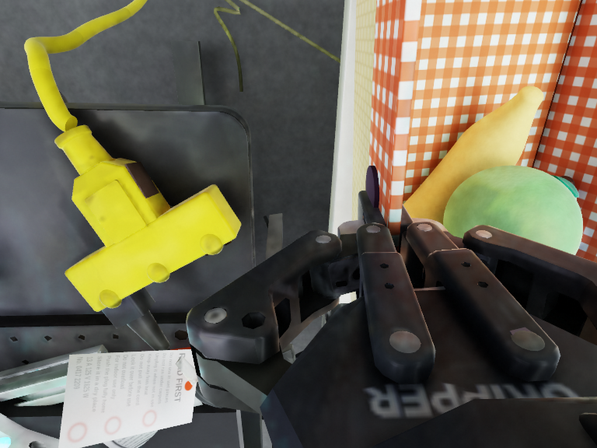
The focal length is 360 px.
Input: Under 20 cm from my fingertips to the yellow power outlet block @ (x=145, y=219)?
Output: Yes
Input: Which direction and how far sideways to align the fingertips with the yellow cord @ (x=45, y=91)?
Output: Close to 17.6 cm to the left.
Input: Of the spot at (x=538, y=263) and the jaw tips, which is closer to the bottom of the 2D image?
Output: The spot at (x=538, y=263) is closer to the bottom edge than the jaw tips.
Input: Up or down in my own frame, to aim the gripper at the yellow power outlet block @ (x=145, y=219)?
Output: Shift down.
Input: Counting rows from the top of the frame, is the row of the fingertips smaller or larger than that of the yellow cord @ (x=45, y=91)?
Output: The row number is larger for the fingertips.
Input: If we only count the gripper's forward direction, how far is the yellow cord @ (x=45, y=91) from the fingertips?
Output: Still 5.1 cm.
